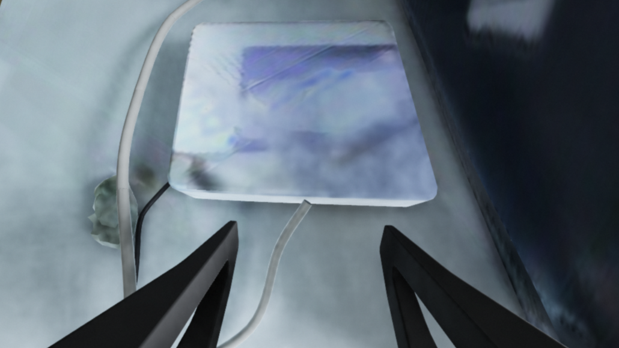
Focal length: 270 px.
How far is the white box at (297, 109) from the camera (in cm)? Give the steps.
Physical size: about 13.9 cm
Opposite edges: (178, 105), (416, 114)
Size in pixels = sqrt((416 - 178)^2 + (114 - 105)^2) = 238 px
Distance from the camera = focal length * physical size / size in pixels = 270 * 13.9 / 238 = 15.8 cm
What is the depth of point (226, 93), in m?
0.159
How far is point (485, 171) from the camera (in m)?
0.153
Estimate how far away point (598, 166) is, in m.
0.100
